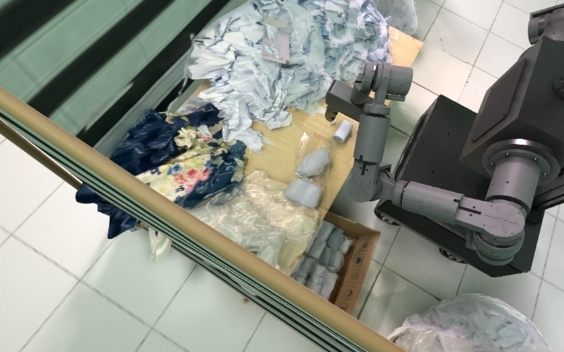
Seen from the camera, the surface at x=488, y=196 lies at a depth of 78 centimeters.
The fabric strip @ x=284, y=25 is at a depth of 124 centimeters.
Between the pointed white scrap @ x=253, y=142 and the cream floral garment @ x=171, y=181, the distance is 32 centimeters.
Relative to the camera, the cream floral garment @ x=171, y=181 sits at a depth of 110 centimeters.
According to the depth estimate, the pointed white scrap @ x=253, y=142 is 123 centimeters from the camera.
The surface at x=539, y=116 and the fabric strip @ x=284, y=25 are 87 centimeters apart.
